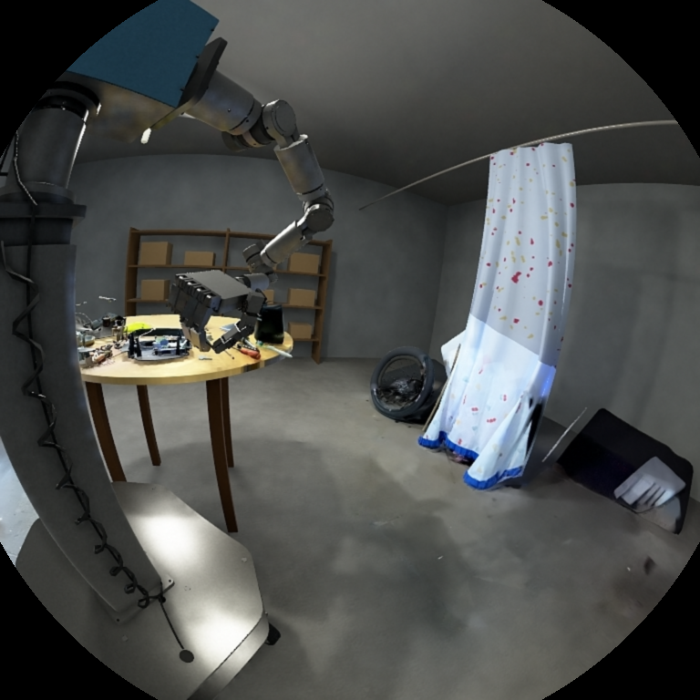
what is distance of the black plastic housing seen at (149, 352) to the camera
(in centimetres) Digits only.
61.3
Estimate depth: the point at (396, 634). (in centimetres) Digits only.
54.7
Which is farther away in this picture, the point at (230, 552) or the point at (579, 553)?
point at (579, 553)
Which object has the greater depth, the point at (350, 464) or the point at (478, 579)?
point at (350, 464)
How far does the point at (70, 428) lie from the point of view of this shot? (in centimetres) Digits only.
20.6
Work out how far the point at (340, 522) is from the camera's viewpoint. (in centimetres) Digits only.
108.4
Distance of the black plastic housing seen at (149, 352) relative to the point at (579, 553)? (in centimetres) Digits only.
197.0
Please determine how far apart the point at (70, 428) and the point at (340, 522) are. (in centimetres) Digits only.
115.7
